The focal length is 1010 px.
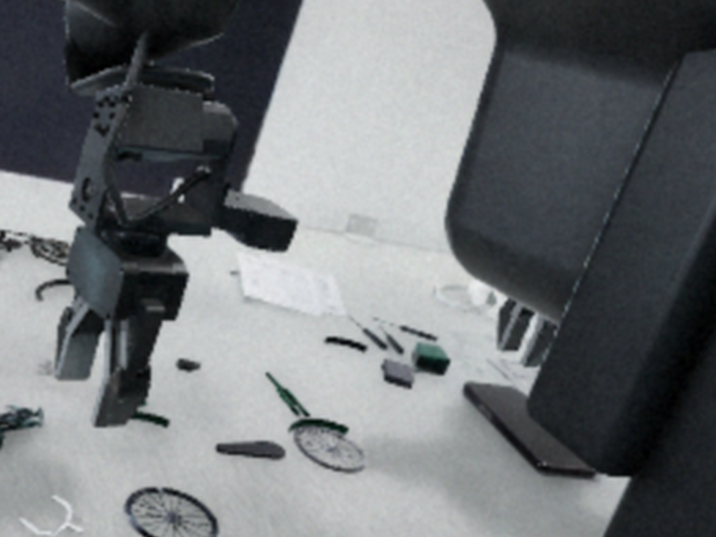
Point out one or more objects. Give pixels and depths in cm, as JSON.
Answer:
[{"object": "white papers", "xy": [322, 294], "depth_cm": 126.3}]

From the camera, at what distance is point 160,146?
646mm

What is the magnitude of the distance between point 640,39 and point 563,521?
560 mm

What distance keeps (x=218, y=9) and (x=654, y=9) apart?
0.30 metres

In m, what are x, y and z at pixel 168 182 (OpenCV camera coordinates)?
(-0.268, -0.122, 1.407)

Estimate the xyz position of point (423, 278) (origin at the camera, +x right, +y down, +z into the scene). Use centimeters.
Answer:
(8.8, 1.3, 148.8)

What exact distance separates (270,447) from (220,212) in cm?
23.4

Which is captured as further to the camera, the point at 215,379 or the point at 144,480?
the point at 215,379

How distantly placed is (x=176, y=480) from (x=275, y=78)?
2.577ft

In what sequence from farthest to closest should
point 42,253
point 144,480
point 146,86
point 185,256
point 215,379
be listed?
point 185,256 → point 42,253 → point 215,379 → point 144,480 → point 146,86

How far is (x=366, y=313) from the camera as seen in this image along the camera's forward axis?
4.133 ft

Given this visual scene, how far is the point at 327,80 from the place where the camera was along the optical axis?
145.3 centimetres

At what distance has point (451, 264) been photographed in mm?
1608

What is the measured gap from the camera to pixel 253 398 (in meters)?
0.93

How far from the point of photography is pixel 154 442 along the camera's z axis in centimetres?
79.6

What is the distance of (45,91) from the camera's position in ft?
4.16

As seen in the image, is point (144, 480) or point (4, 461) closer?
point (4, 461)

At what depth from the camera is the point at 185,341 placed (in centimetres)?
99.7
